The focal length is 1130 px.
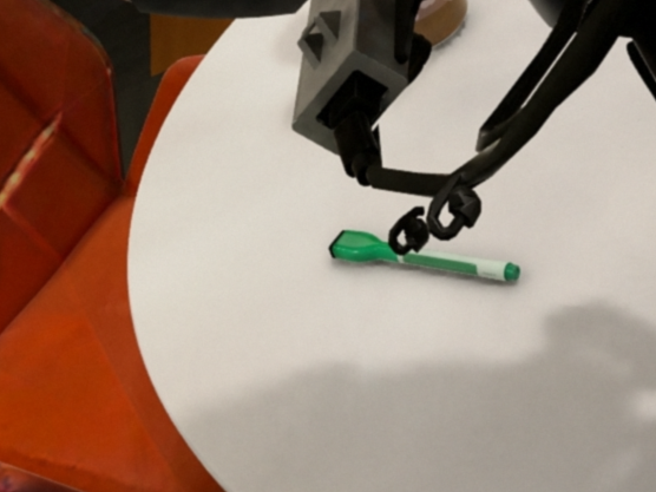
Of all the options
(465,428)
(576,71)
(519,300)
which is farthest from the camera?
(519,300)

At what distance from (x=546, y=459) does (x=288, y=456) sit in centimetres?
13.5

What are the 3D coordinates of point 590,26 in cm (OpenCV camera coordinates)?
(5.3, -4.4, 23.0)

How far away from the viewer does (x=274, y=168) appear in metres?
0.784

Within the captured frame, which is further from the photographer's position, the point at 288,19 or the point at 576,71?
the point at 288,19

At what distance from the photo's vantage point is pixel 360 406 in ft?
1.934

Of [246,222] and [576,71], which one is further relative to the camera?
[246,222]

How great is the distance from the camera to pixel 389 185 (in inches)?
11.49

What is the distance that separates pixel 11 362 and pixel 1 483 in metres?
0.369

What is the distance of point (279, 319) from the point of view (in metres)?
0.664

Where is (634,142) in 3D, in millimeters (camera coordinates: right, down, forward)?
(178, -61, 665)

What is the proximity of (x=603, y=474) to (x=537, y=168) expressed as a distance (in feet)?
0.748

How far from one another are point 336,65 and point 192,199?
47.7cm

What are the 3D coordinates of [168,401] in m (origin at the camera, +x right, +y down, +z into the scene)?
(-0.092, 0.089, 0.647)

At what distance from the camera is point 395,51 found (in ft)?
1.075

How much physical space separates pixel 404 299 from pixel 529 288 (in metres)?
0.072

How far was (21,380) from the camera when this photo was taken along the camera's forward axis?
3.896ft

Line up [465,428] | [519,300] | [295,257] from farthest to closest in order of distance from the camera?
[295,257] > [519,300] > [465,428]

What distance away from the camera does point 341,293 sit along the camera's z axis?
66.1 cm

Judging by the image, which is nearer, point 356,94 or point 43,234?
point 356,94

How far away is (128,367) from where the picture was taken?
1.128 meters

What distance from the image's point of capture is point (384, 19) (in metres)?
0.341

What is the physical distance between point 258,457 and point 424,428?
0.090 m
